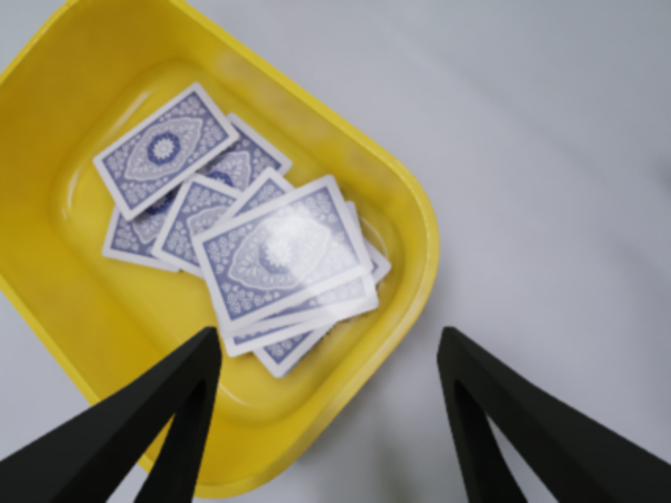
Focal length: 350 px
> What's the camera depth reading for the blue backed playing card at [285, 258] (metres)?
Roughly 0.187 metres.
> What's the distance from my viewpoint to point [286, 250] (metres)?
Point [286, 250] sits about 0.188 metres away.
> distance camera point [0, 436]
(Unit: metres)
Looks like 0.222 metres.
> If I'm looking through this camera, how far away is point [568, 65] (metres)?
Its depth is about 0.199 metres.
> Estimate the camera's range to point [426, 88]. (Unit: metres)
Close to 0.210 metres.
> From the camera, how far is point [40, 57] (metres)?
Its depth is about 0.190 metres.
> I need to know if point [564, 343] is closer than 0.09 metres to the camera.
no
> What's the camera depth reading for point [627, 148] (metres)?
Around 0.188 metres.
